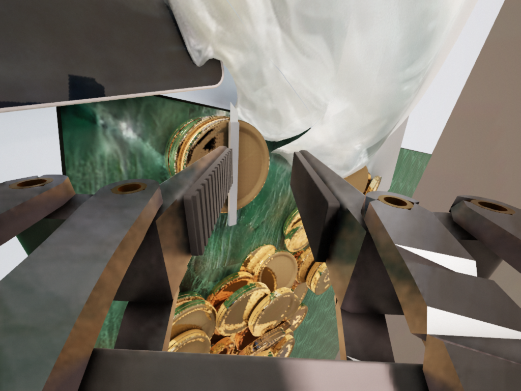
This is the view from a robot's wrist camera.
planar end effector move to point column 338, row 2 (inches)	right: 2, then up: 4
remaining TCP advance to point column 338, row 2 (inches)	2
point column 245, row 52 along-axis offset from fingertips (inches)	2
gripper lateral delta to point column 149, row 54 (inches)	left: 3
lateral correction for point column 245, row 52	left
